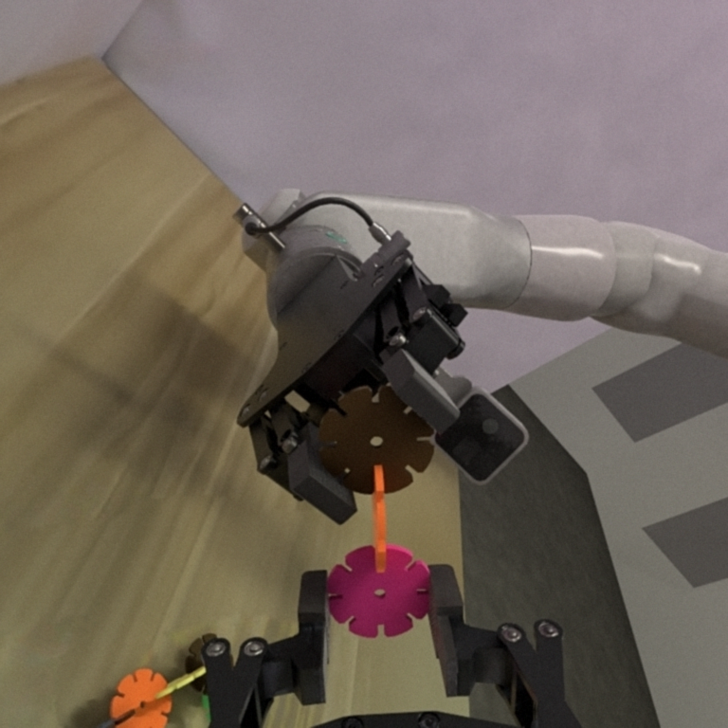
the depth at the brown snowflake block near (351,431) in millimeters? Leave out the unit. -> 152
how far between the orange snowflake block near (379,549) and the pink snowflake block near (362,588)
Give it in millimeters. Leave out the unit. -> 28
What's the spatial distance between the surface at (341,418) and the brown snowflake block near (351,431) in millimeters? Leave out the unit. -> 5
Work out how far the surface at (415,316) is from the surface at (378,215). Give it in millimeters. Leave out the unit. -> 205
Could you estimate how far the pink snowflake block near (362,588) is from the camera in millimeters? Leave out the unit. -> 166
